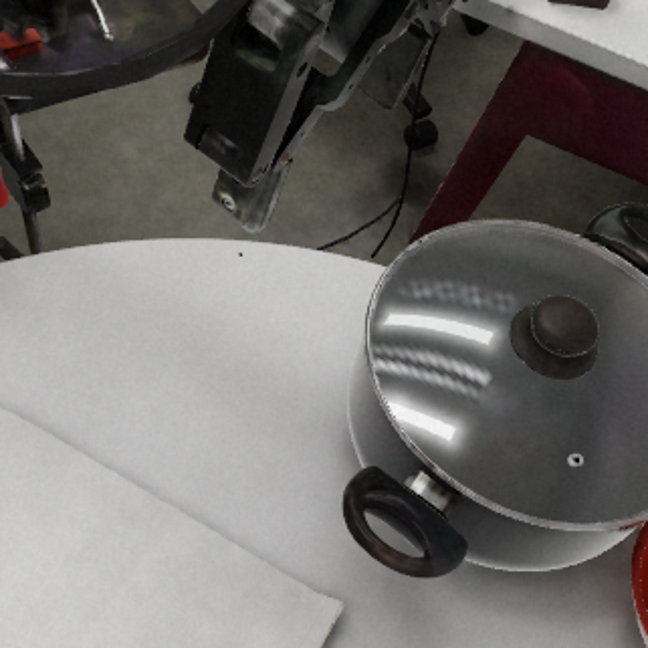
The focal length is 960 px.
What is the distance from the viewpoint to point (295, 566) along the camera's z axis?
2.117 ft

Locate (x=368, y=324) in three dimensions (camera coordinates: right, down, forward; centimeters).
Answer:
(3.0, 0.1, 63.3)

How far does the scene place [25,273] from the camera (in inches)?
29.27

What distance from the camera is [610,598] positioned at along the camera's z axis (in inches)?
26.51

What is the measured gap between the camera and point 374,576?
651 mm

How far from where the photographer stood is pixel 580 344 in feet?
1.966

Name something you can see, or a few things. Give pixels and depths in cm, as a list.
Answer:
- glass pot lid [501, 317]: 63.4 cm

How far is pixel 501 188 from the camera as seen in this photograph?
1988 mm

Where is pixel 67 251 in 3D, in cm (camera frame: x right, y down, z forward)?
(-20.3, -5.7, 76.3)

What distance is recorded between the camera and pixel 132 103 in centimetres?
193.4

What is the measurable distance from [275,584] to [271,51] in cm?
44.3

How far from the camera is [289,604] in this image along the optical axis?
62.3 cm
